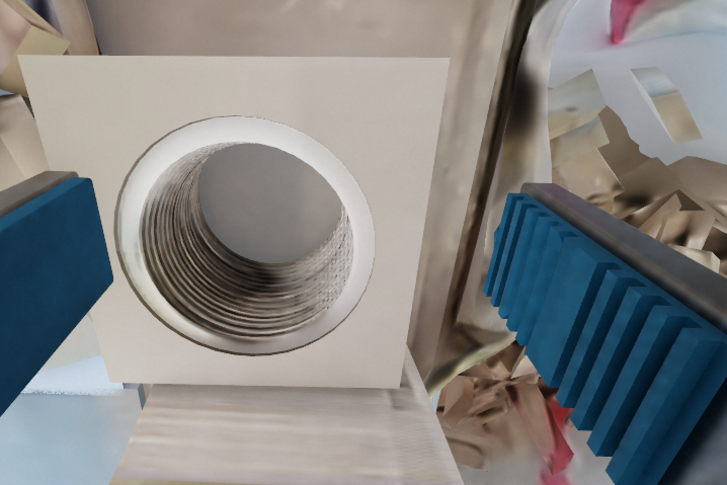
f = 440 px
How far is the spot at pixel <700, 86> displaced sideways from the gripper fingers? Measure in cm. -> 21.8 cm right
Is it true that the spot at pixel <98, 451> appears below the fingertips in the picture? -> yes
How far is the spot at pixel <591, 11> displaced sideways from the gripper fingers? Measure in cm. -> 13.5 cm right
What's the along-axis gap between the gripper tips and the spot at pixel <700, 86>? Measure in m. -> 0.194 m
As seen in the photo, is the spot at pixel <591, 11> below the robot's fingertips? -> no
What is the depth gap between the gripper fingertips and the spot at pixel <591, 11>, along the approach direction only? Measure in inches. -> 6.7 in
